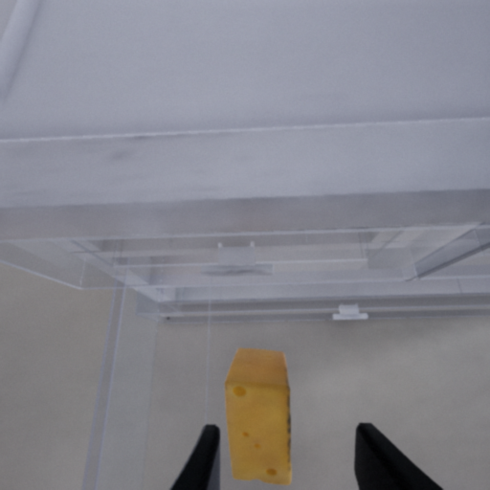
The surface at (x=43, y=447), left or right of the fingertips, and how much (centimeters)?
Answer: 19 cm to the left.
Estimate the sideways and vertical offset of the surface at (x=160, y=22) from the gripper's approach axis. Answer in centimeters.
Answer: 4 cm to the left and 15 cm up.
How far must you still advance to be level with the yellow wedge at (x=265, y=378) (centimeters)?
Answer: About 4 cm.
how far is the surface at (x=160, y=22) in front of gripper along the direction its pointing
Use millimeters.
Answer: About 9 mm.
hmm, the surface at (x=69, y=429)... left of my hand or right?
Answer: Left.
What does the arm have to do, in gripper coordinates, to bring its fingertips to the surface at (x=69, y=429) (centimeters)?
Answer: 17 cm to the left, 11 cm down and 14 cm forward.
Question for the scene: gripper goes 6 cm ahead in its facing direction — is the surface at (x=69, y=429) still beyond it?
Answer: Yes.
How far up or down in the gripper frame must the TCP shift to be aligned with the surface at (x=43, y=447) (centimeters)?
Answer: 12 cm down.
